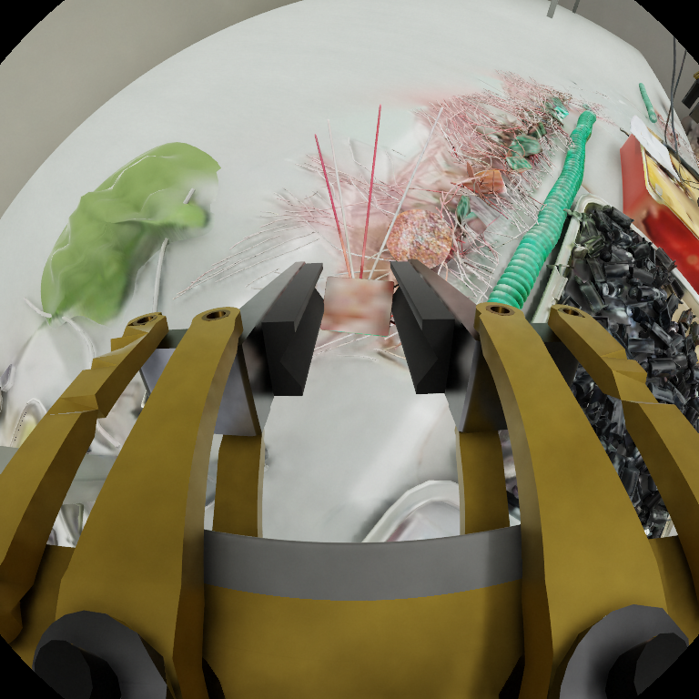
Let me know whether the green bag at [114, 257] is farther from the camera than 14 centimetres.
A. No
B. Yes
B. Yes
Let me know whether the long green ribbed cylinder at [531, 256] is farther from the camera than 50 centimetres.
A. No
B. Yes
A. No
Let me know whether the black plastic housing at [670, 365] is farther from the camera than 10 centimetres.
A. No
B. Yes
B. Yes
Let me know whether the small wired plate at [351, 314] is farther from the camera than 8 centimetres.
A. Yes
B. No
A. Yes
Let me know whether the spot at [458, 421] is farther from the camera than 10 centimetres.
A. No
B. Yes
A. No
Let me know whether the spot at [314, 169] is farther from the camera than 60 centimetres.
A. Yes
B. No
B. No
